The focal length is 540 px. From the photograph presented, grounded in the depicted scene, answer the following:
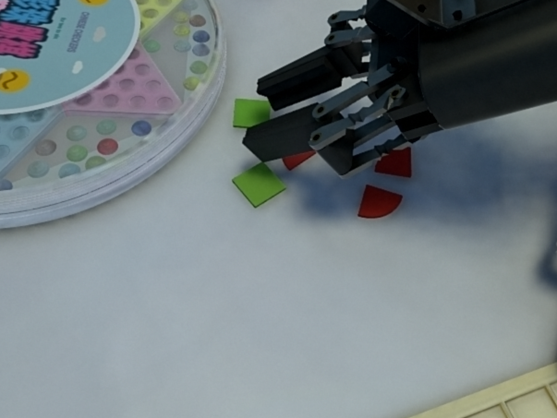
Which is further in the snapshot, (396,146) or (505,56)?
(396,146)

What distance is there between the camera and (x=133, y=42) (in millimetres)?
377

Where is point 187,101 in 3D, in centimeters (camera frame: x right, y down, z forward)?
(-6.0, -7.3, 35.4)

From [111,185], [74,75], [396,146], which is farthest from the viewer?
[74,75]

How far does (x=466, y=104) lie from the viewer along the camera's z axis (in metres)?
0.248

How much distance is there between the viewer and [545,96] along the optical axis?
23.6cm

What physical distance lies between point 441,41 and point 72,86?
0.236 m

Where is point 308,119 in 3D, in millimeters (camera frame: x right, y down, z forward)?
(17, -51, 303)

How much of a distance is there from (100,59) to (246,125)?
110 millimetres

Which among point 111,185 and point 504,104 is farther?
point 111,185

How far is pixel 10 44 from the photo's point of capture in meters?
0.365

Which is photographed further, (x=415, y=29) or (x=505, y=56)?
(x=415, y=29)

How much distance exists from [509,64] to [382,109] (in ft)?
0.200

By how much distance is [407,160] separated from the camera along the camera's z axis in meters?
0.379

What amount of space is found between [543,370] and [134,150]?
0.271 meters

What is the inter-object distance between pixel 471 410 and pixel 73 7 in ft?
1.227

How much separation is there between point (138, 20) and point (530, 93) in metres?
0.279

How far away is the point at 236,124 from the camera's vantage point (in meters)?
0.382

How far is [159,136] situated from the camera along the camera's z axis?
1.114ft

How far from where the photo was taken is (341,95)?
0.944 feet

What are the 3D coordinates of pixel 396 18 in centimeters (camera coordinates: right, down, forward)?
(5.8, -9.3, 25.5)

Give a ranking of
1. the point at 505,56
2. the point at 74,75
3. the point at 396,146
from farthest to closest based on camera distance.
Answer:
the point at 74,75, the point at 396,146, the point at 505,56

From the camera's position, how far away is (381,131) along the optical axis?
0.989 ft
